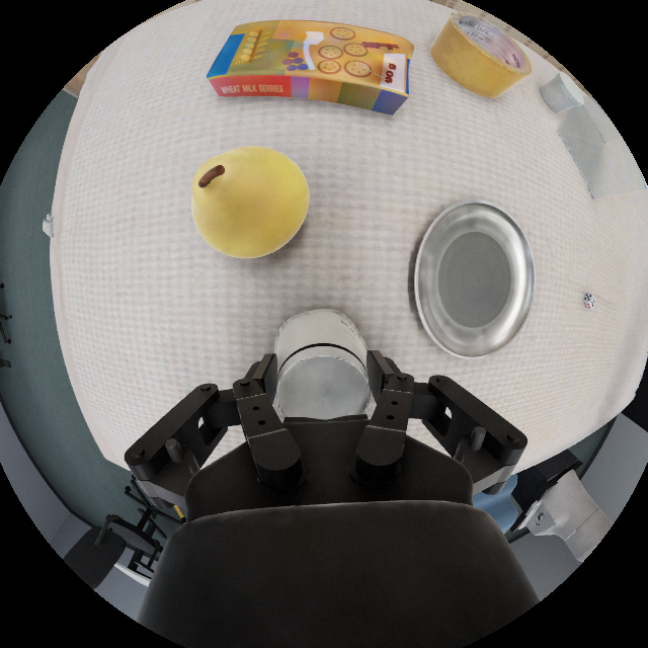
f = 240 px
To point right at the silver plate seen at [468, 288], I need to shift 127 mm right and 49 mm up.
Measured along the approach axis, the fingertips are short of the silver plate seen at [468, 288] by 42 mm.
